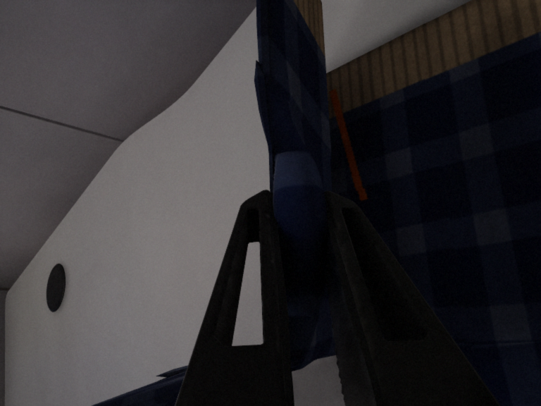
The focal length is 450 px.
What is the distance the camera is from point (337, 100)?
0.269 m

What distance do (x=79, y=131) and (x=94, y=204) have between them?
89 millimetres

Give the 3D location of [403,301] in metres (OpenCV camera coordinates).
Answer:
(0.026, 0.019, 0.088)

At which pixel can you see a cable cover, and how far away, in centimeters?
[53, 280], 55.7 centimeters

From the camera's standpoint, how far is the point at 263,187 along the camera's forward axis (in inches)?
12.28

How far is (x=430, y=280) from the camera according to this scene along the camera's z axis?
210 mm

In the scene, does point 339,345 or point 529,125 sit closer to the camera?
point 339,345

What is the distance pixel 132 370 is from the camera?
0.397 metres

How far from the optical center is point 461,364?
0.071 meters

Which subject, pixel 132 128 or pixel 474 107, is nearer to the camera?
pixel 474 107

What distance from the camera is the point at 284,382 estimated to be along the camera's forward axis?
0.069m

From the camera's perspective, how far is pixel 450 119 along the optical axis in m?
0.216

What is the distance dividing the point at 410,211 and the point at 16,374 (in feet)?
2.008

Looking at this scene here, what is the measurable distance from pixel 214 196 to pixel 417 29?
0.617ft

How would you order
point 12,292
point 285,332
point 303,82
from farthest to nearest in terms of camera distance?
point 12,292
point 303,82
point 285,332

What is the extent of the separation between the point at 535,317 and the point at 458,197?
0.059m

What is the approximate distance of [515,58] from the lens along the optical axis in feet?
0.652

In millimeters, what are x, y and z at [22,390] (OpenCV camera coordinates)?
(-323, 244, 583)
